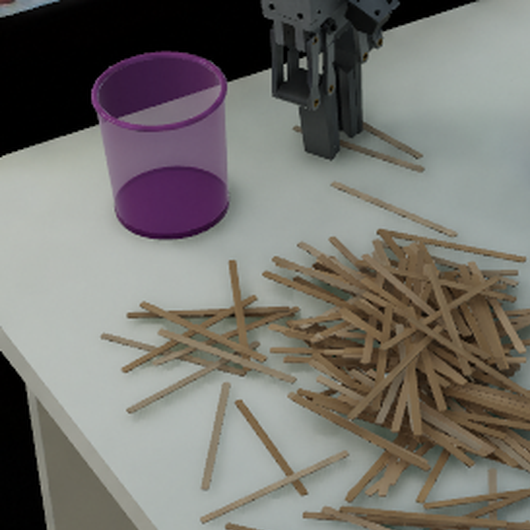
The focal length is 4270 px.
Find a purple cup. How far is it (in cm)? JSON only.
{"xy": [185, 175], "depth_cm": 286.8}
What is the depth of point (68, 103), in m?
3.06
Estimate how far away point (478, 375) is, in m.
2.75
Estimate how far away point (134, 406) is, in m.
2.75
